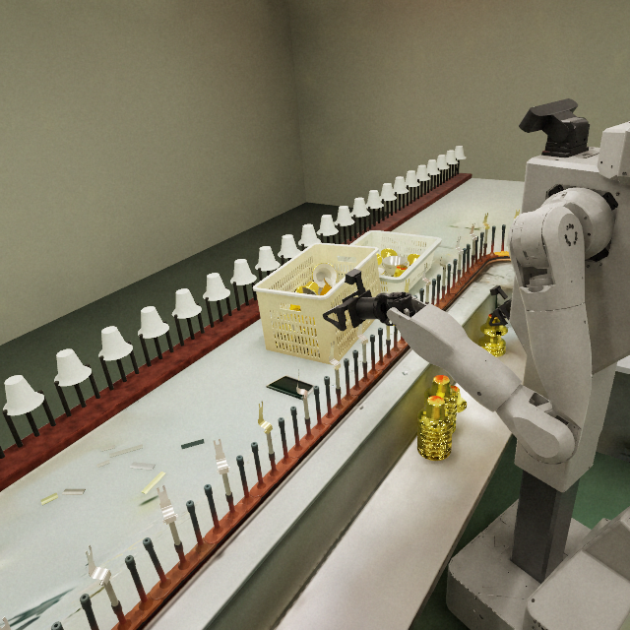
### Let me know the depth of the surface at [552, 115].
1.15 metres

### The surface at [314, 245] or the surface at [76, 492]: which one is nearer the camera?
The surface at [76, 492]

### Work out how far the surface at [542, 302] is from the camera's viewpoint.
1.04 metres

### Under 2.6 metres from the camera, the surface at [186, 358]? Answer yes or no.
Yes

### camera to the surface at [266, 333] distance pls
1.85 metres

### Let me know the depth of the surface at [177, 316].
1.84 metres

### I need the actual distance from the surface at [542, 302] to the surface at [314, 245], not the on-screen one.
1.18 metres

